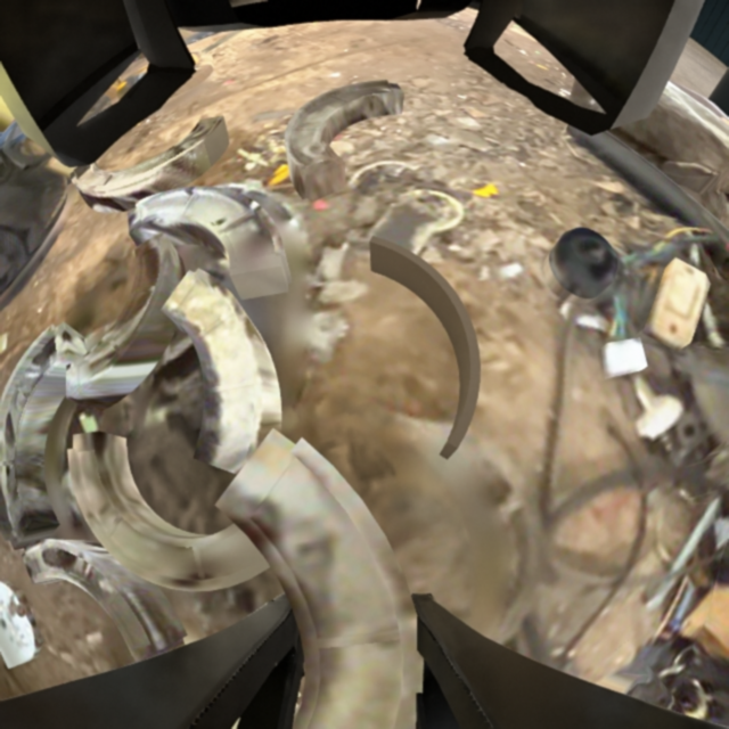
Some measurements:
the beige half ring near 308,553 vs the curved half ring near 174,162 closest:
The beige half ring.
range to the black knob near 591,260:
15.7 centimetres.
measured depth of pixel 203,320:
15.5 centimetres.
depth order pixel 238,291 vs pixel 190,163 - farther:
Pixel 190,163.
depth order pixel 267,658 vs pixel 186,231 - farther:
Pixel 186,231.
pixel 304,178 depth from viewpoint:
19.6 centimetres.
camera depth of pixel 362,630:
6.5 centimetres.
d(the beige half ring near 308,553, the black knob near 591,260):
17.4 centimetres.
